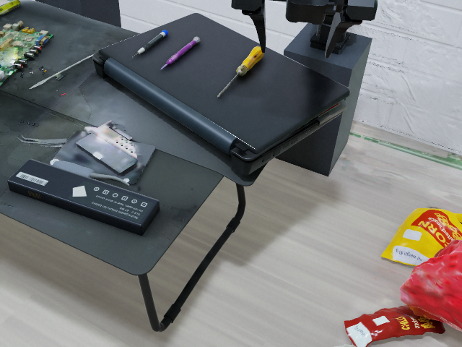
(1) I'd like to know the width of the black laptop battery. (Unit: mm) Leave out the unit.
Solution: 54
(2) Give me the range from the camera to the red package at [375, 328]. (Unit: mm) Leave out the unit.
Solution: 894
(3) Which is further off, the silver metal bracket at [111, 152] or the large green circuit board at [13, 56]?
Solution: large green circuit board
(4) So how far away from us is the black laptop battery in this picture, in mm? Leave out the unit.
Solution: 731
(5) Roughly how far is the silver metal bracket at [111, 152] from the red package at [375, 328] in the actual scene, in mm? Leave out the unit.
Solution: 512
